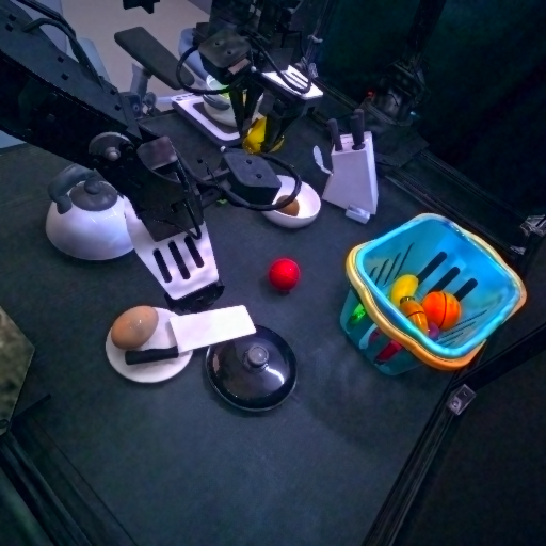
Input: What is the distance between the camera and the toy cleaver @ 236,317?
Output: Around 0.513 meters.
Input: For this photo, is the kettle lid @ 91,193 or the surface at 334,46 closer to the camera?
Output: The kettle lid @ 91,193.
Input: Say the depth of the surface at 452,342.
Output: Around 0.516 meters.
Input: Can you tell how far the orange fruit @ 454,307 is from the camera?
Output: Around 0.587 meters.
Input: Which sits further from the lens, the egg @ 138,319 or the toy knife block @ 350,194?
Output: The toy knife block.
Input: From the camera's point of view, is the blue basket @ 502,294 or the black toy pot lid @ 257,379 farther away?
Output: The blue basket.
Input: Tell me the distance from the viewpoint to the surface at 371,522.
Output: Around 0.419 meters.
Input: I'd like the distance from the camera to the surface at 379,532.
Output: Around 0.397 meters.
